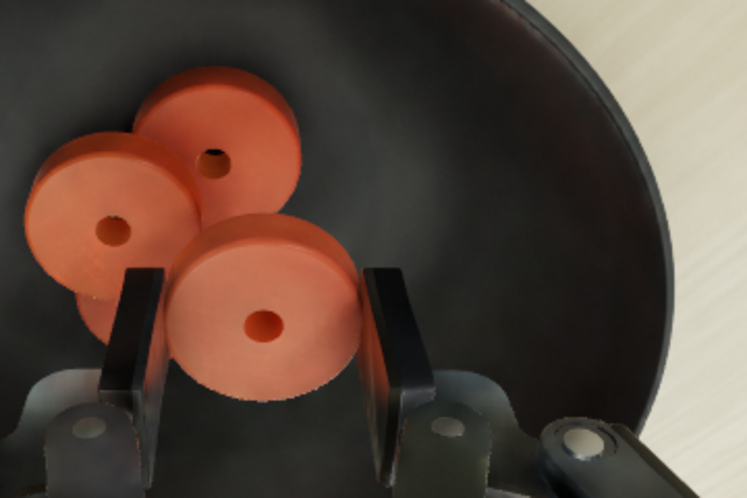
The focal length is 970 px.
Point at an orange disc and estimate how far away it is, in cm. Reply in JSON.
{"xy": [256, 181], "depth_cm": 20.8}
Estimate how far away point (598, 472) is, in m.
0.131
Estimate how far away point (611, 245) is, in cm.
17.6
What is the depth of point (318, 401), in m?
0.245
